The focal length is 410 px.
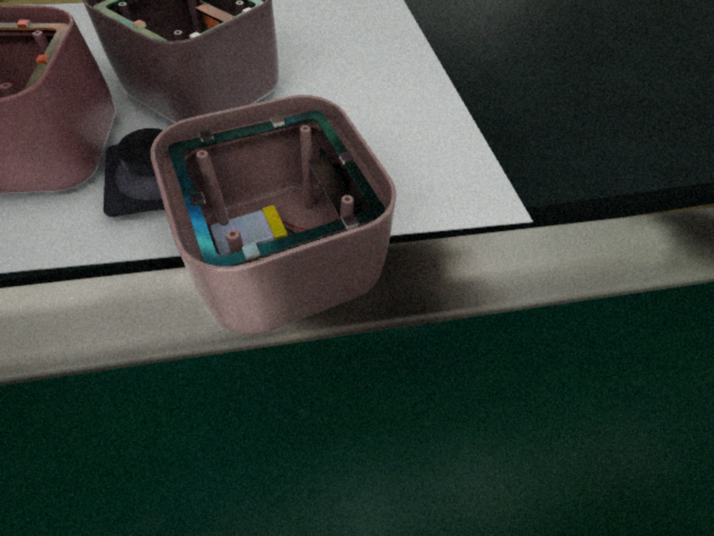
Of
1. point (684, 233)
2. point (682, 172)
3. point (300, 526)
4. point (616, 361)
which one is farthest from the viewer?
point (682, 172)

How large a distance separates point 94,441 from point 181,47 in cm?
18.4

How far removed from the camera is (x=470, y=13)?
1.180 ft

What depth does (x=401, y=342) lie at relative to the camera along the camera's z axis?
0.189 m

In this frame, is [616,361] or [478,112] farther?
[478,112]

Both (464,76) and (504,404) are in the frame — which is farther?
(464,76)

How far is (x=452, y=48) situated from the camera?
0.326 m

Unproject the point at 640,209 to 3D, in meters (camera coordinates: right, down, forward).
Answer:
(0.185, -0.038, 0.265)

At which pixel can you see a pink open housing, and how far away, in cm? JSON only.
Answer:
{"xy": [295, 164], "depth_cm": 21.7}

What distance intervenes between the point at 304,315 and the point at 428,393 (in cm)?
6.4

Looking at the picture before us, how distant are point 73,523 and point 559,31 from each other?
1.486 ft

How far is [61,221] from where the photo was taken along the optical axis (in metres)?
0.208

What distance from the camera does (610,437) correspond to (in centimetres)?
17.1

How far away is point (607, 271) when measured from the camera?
0.697 ft

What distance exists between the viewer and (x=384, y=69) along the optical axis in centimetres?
30.1

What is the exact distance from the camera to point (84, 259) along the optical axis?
0.644 ft

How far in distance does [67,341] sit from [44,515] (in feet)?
0.214

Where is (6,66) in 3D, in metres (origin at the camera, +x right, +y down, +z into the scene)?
(-0.203, -0.116, 0.235)
